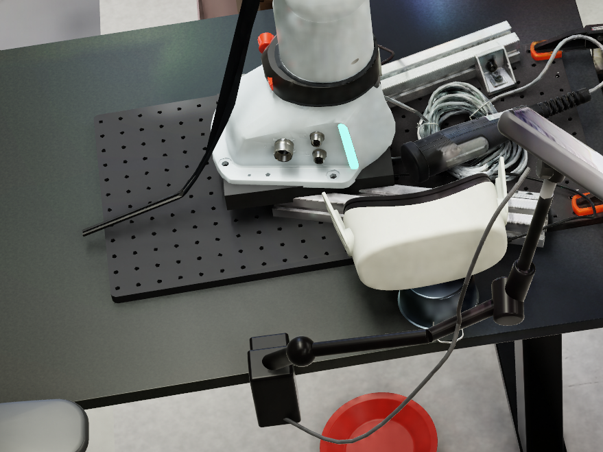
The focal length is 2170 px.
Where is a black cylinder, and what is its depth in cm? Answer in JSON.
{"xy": [429, 155], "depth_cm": 260.1}
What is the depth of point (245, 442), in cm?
330.0
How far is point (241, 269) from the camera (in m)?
2.581
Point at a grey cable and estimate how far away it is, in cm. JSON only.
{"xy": [480, 103], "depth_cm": 268.6}
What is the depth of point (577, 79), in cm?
275.1
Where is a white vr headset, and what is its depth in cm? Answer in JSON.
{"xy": [442, 252], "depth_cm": 242.8}
